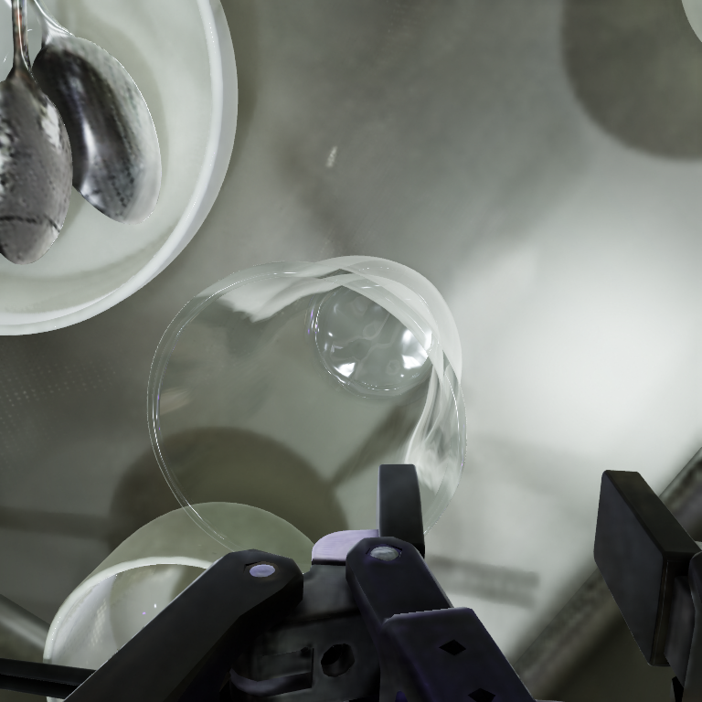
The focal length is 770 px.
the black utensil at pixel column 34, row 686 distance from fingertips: 20.2 centimetres
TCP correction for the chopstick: 14.1 centimetres left and 10.5 centimetres down
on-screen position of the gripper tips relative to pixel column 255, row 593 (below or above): above
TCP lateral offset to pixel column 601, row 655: 6.4 centimetres right
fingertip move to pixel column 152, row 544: 10.6 centimetres left, 6.1 centimetres down and 9.4 centimetres forward
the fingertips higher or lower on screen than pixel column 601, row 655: higher
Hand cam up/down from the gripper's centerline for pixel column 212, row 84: up
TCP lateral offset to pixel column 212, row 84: 7.7 centimetres left
